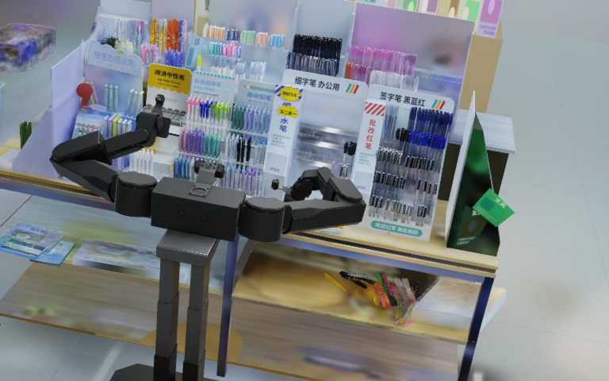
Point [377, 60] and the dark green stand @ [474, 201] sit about 0.63 meters from each other.
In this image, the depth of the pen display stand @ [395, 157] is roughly 3.09 meters.
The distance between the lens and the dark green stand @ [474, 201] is 3.02 meters.
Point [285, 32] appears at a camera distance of 3.26 meters.
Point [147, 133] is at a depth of 2.76 meters.
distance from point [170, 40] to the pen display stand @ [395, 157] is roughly 0.98 meters
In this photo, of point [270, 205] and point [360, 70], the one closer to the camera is point [270, 205].
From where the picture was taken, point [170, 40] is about 3.26 meters away.
